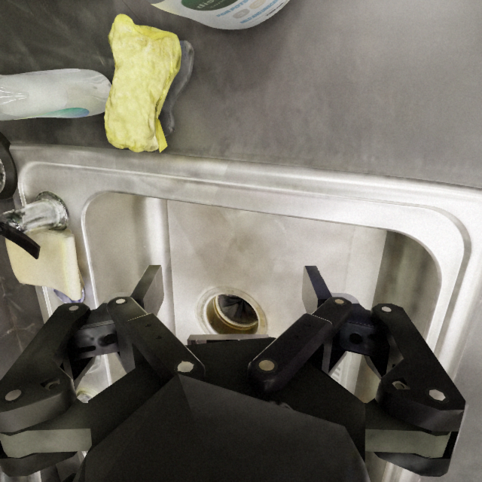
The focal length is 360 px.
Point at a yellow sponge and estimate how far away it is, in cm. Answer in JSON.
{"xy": [165, 61], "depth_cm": 28.6}
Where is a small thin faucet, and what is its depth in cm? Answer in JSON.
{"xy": [13, 234], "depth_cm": 35.7}
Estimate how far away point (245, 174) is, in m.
0.32
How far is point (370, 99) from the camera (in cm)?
26.9
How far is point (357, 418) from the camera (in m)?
0.10
